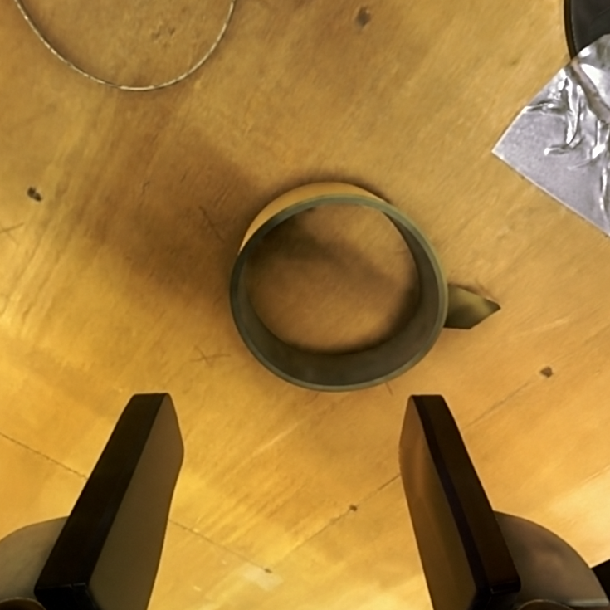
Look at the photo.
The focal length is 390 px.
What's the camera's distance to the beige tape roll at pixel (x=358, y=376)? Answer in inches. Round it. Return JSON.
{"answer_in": 7}
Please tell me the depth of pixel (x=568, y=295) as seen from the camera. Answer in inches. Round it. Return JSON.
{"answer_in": 7}
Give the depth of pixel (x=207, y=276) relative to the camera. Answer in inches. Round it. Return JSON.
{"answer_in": 7}
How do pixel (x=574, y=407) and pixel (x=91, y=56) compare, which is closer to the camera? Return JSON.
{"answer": "pixel (x=91, y=56)"}
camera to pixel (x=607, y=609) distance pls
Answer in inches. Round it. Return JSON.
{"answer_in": 2}
